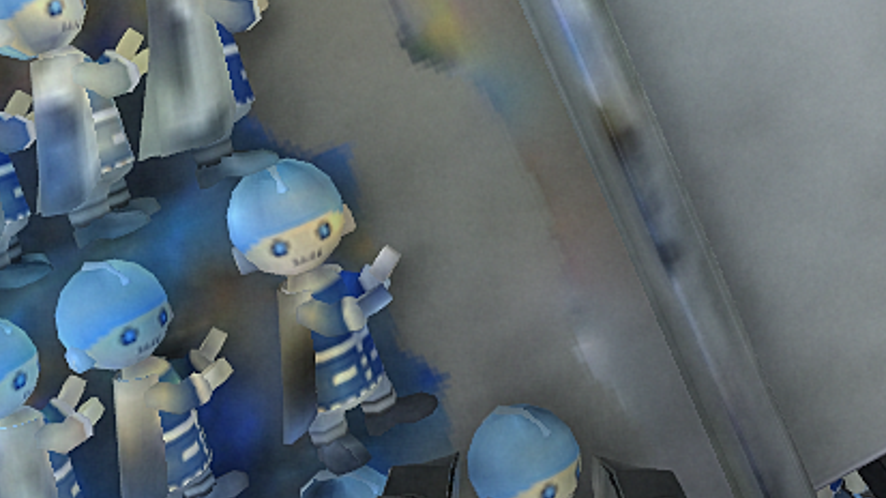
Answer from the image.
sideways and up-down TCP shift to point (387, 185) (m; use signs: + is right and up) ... (-0.030, 0.060)
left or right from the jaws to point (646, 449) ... right
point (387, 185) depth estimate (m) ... 0.235
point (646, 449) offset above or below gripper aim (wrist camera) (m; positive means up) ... 0.002
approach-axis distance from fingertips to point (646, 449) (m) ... 0.005
